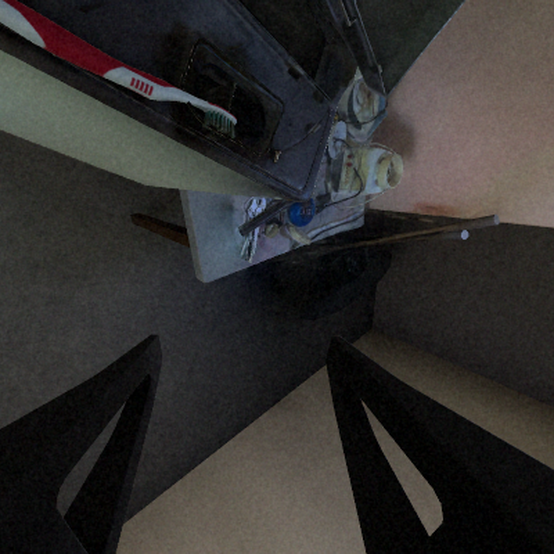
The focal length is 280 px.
I need to point straight at point 449,14. How much left/right, how much up/down in cm? Format: JSON Use signs: + is right and up. Answer: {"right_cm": 19.0, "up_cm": 16.0}
Point 449,14 — how far ahead of the fingertips along the approach axis in cm? Format: JSON Answer: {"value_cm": 27.5}
